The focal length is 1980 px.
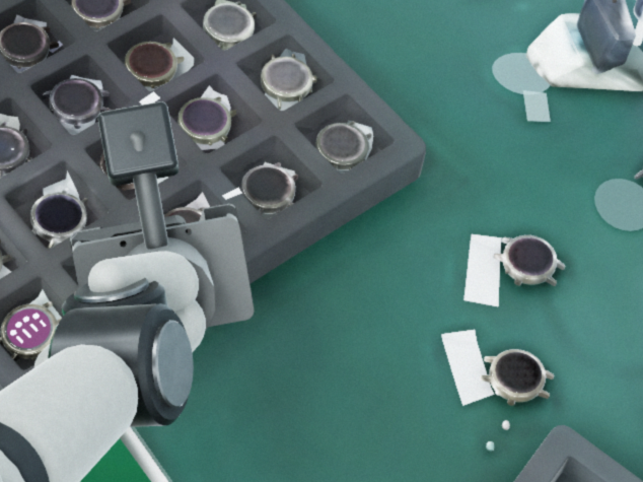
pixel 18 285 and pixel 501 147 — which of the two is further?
pixel 501 147

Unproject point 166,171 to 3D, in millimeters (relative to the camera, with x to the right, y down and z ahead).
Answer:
(-92, -41, 1176)

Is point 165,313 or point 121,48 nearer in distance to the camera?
point 165,313

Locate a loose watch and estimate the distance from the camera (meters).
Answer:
(528, 252), 1.481 meters

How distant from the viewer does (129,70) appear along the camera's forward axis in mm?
1509

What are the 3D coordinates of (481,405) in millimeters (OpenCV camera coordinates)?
(115, 118, 1421)

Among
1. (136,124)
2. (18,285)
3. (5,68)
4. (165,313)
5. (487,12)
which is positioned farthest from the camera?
(487,12)

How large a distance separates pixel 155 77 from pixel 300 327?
234 millimetres

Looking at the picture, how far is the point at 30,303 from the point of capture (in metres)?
1.410

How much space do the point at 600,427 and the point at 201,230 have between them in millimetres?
378

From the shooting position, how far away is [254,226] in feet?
4.732

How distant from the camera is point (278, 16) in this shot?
5.093ft

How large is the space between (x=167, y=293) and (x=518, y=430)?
1.256ft

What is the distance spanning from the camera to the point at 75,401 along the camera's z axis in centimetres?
94.8

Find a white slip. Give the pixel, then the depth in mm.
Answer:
[483,286], 1475 mm

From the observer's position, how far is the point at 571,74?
5.158 ft

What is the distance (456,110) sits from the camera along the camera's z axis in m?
1.564

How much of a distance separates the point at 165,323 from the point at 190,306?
4.43 inches

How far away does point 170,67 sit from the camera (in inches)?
60.18
